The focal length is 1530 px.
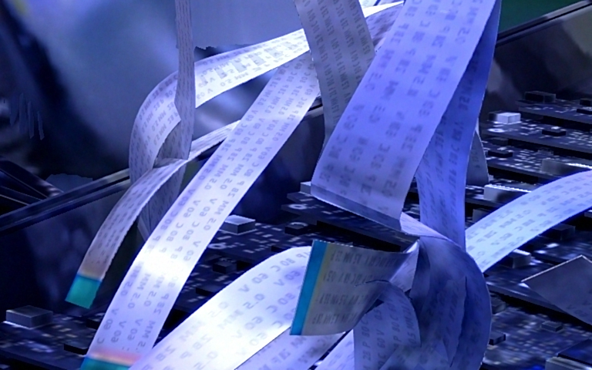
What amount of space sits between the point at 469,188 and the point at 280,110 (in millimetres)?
85

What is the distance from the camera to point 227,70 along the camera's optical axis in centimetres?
37.6

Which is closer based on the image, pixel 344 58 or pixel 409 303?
pixel 409 303

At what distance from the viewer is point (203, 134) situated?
649mm

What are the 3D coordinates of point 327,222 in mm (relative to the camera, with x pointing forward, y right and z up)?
(412, 9, -10)

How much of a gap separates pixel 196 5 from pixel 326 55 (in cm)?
28.7

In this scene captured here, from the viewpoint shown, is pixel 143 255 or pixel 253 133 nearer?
pixel 143 255

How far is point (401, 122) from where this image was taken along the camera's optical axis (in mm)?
233

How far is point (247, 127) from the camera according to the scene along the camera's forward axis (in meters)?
0.37

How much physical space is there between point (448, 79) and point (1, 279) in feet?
0.57

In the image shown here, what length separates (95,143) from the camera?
2.135 ft

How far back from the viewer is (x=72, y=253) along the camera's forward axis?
39.2 cm

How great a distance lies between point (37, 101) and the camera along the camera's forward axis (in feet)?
2.12

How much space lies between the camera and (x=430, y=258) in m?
0.28

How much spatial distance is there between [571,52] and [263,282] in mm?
353

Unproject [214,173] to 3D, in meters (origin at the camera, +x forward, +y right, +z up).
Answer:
(0.359, -0.019, 0.003)

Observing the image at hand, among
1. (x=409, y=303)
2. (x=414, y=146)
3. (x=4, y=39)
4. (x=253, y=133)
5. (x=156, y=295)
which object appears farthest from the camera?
(x=4, y=39)
